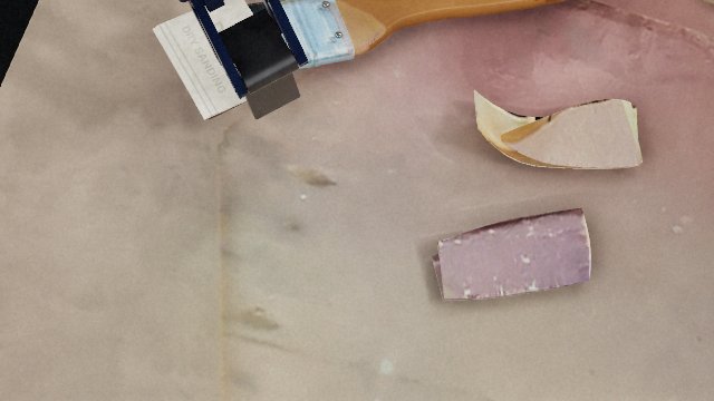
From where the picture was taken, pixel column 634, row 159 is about 95.3 cm away.
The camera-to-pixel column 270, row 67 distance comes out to 83.9 cm.
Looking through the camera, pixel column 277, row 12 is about 83.1 cm away.
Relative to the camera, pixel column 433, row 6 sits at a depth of 98.5 cm.
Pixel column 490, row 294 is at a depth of 90.6 cm.
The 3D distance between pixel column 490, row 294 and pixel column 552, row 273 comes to 3.0 cm.
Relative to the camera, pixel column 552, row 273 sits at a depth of 91.6 cm.
